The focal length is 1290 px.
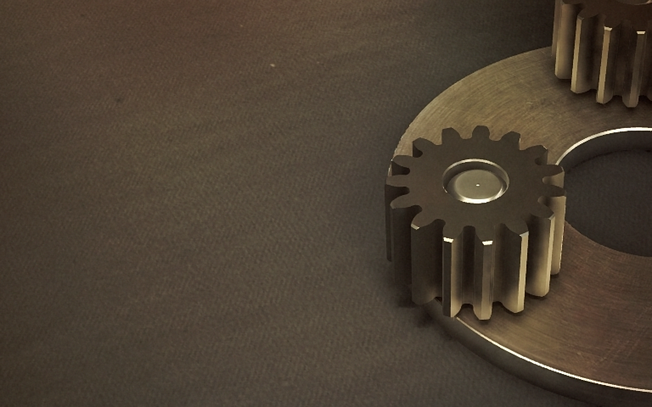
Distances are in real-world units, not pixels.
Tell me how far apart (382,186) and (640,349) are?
91 mm

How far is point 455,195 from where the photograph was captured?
0.30 meters

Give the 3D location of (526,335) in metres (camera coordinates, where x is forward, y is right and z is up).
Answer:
(0.300, 0.047, -0.031)

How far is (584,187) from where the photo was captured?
0.35m

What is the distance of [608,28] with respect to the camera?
1.131 feet

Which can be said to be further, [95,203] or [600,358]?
[95,203]

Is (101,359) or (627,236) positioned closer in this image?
(101,359)

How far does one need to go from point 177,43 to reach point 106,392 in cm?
14.4

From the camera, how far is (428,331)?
0.31 m

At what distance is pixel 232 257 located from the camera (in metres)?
0.34

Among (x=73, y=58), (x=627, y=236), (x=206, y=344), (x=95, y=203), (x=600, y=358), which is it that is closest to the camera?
(x=600, y=358)

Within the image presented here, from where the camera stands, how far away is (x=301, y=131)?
0.38 metres

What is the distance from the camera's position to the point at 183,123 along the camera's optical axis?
1.248 ft

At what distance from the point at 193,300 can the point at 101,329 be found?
0.02 metres

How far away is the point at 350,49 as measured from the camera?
15.91 inches

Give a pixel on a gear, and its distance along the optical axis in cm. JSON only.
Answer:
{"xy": [480, 248], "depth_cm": 28.7}

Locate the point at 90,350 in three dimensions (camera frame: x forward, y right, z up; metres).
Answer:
(0.315, -0.058, -0.036)

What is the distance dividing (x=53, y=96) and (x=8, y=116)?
15mm
